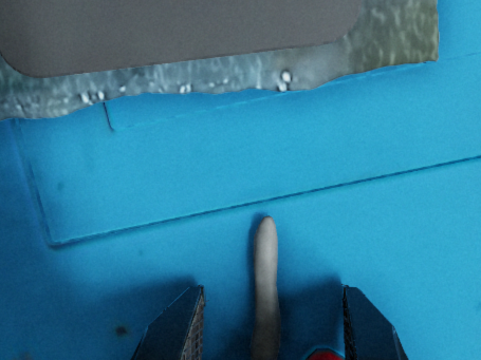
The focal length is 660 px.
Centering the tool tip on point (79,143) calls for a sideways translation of 40 mm left.
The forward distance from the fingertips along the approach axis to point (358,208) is 12 mm.
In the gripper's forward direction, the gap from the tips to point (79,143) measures 20 mm.
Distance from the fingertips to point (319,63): 49 mm.
